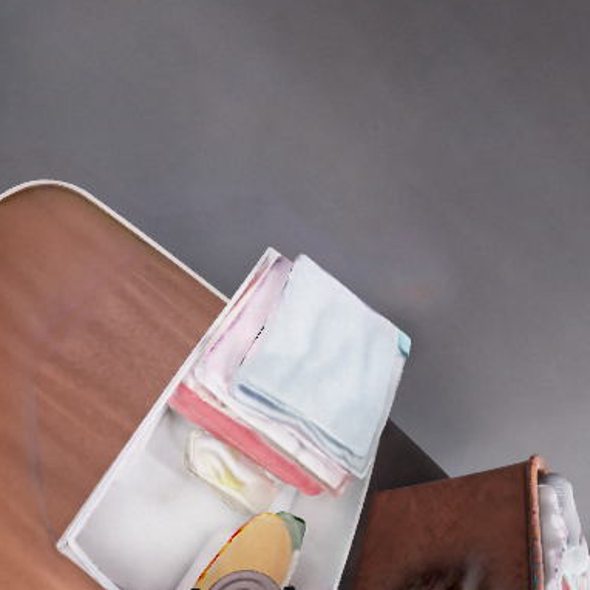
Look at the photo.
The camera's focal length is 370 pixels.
spatial distance the brown woven basket located at (471,533) to the spot at pixel (153,298) (centimetres):
42.1
camera proximity the pale pink towel located at (215,372) vs the pale blue towel located at (346,400):
pale pink towel
the brown woven basket located at (471,533) distance to camera (centimetres):
23.4
the spot at pixel (153,298) distance from viewpoint (centimetres):
43.0
which nearer the spot at pixel (278,203) or the white crumpled cloth located at (550,538):
white crumpled cloth located at (550,538)
the spot at pixel (169,342) range from camera (centimetres):
40.6
camera depth of the spot at pixel (298,354) (centimetres):
31.5
distance camera to the spot at pixel (430,352) (centimetres):
58.8
